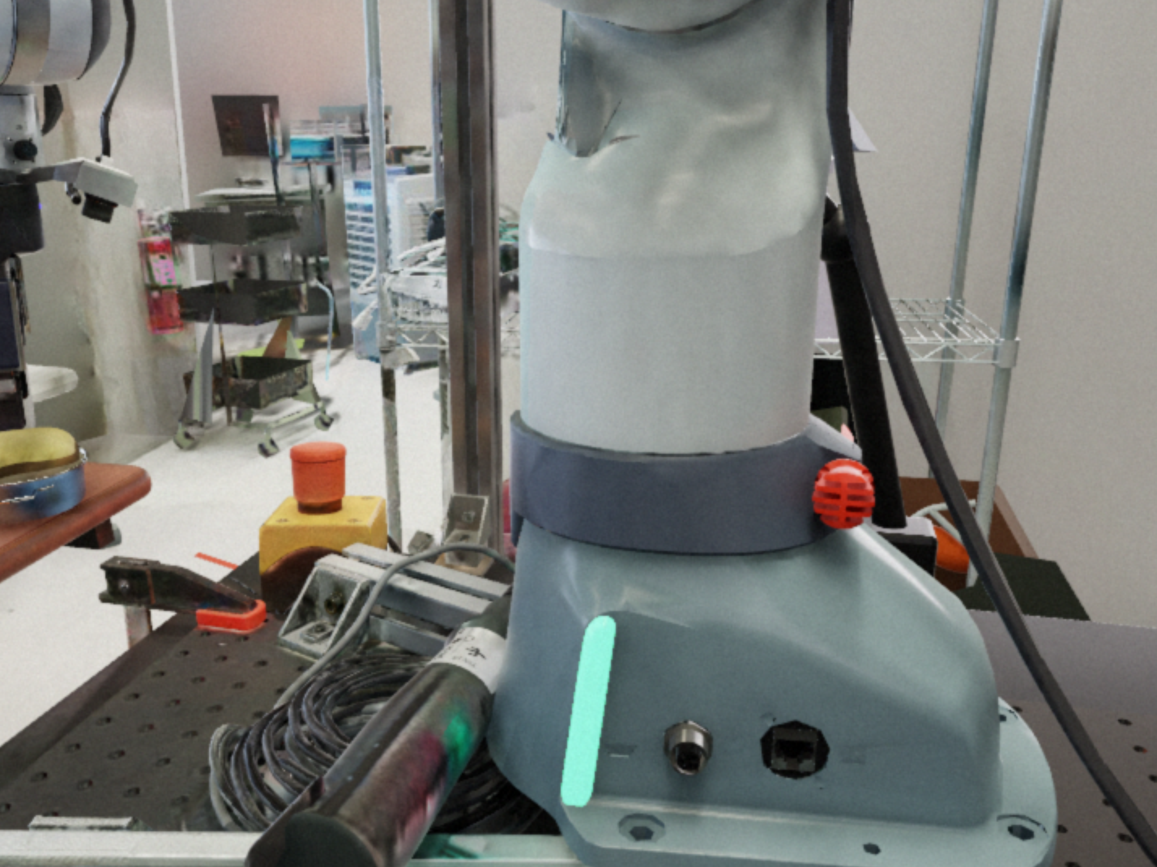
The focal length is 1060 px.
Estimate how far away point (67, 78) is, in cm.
63.6
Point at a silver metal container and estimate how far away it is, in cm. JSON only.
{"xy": [44, 499], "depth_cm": 73.4}
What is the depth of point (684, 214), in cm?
34.0
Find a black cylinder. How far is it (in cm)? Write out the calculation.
Position in the image: (423, 747)
Edge pixels: (366, 725), (445, 799)
Size in pixels = sqrt((445 - 366)^2 + (799 - 725)^2) = 108 px
Real size ≈ 4.1 cm
Distance from the camera = focal length * real size / size in pixels = 1060 * 4.1 / 108 = 40.2 cm
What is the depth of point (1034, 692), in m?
0.59
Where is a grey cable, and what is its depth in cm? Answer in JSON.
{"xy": [344, 640], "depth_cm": 59.1}
